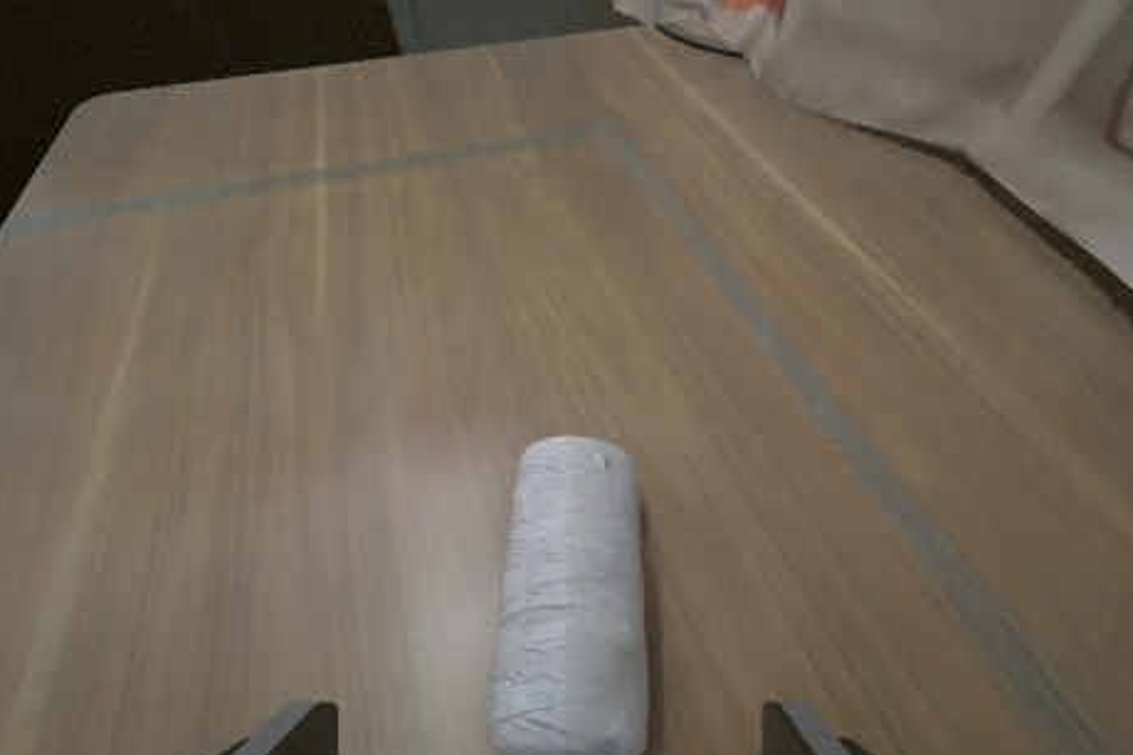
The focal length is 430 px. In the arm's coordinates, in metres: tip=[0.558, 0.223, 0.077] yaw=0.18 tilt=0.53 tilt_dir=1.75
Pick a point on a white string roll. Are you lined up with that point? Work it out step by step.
White string roll: pixel (581, 507)
Spot straight below the gripper: (561, 725)
Error right in the picture ≈ 0.006 m
Error up in the picture ≈ 0.060 m
Picture right, in the arm's axes = (cos(yaw), sin(yaw)) = (cos(0.18), sin(0.18)) = (0.984, 0.179)
Picture up, in the arm's axes = (-sin(yaw), cos(yaw)) = (-0.179, 0.984)
Move = error right × picture right + error up × picture up = 0.006 × (0.984, 0.179) + 0.060 × (-0.179, 0.984) = (-0.005, 0.060) m
New position = tip + move = (0.558, 0.223) + (-0.005, 0.060) = (0.553, 0.283) m
Distance to move = √((-0.005)² + 0.060²) = 0.060 m
Lined up (within 0.02 m)? 0.060 ≥ 0.02, so no
